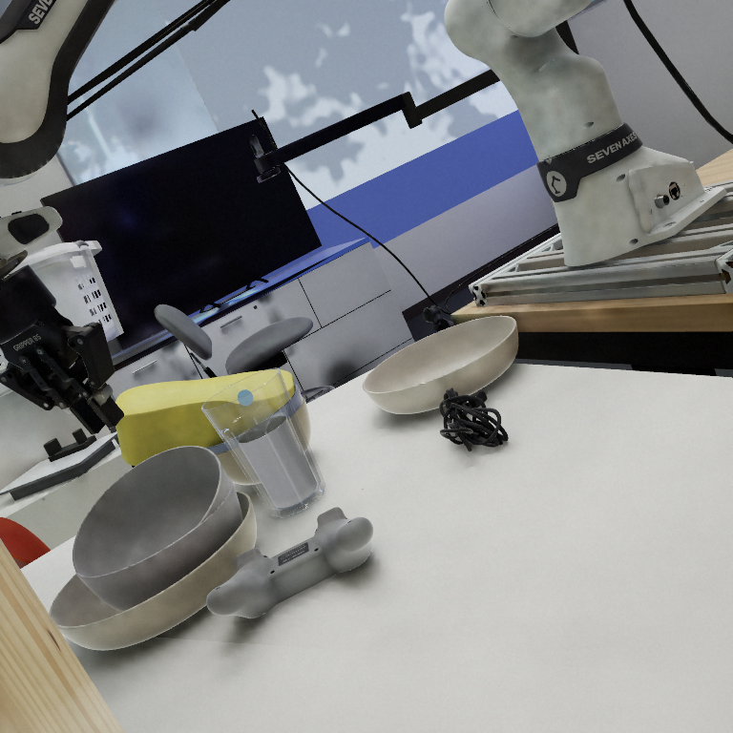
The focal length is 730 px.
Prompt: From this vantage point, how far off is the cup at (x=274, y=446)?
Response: I'd estimate 768 mm.

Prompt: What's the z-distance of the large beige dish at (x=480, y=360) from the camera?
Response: Close to 863 mm.

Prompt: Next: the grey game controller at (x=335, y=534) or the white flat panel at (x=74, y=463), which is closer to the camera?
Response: the grey game controller

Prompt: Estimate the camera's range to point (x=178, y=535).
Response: Approximately 781 mm.

